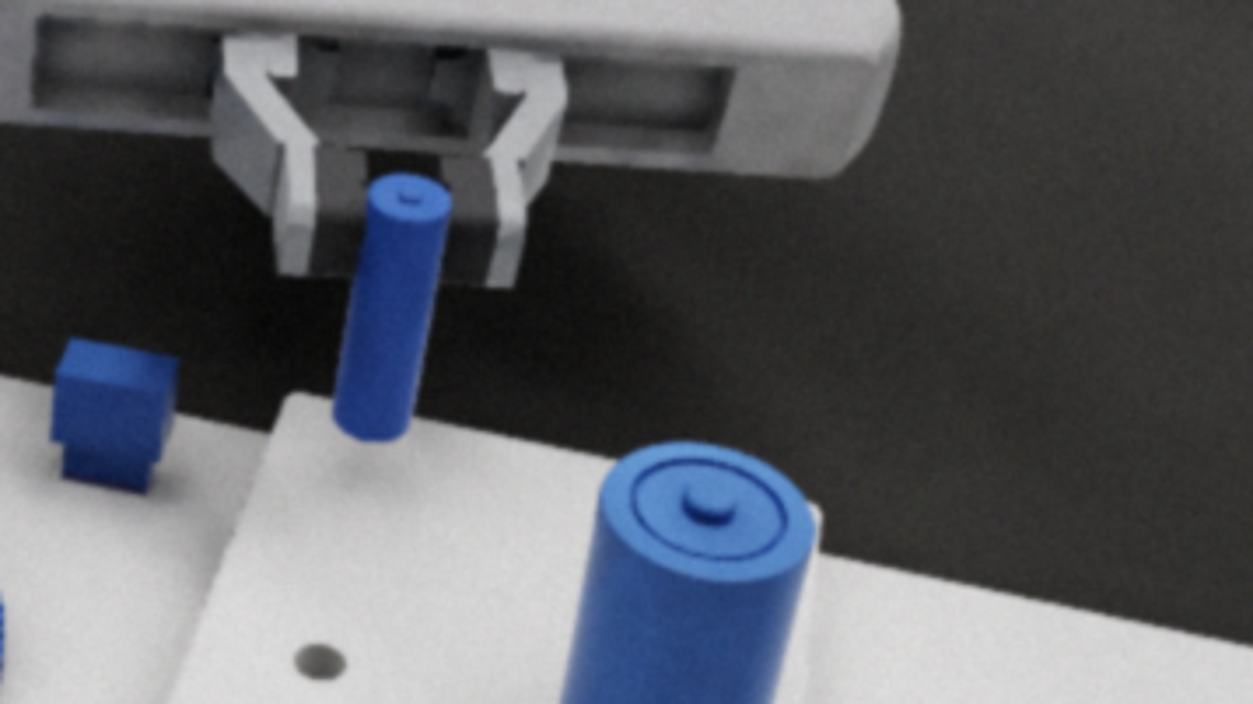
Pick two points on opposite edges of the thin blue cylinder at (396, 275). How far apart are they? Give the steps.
Real size: about 5.1 cm
Edges: (367, 441), (414, 175)
Size in the image = sqrt((414 - 367)^2 + (441 - 175)^2) = 270 px
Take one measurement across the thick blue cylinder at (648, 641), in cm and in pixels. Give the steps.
Real size: about 3.3 cm
Edges: (574, 623), (780, 674)
Size in the image = sqrt((780 - 574)^2 + (674 - 623)^2) = 212 px
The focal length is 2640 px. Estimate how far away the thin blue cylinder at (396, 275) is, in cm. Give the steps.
Depth = focal length * real size / size in the image = 2640 * 5.1 / 270 = 49.9 cm
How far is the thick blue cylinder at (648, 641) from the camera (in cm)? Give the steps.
Depth = focal length * real size / size in the image = 2640 * 3.3 / 212 = 41.1 cm
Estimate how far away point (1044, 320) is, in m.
0.608
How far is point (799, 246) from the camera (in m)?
0.624
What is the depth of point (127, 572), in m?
0.489
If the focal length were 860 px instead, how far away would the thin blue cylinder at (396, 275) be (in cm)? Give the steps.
Depth = focal length * real size / size in the image = 860 * 5.1 / 270 = 16.2 cm
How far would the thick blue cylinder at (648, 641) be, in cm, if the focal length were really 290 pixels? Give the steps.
Depth = focal length * real size / size in the image = 290 * 3.3 / 212 = 4.5 cm
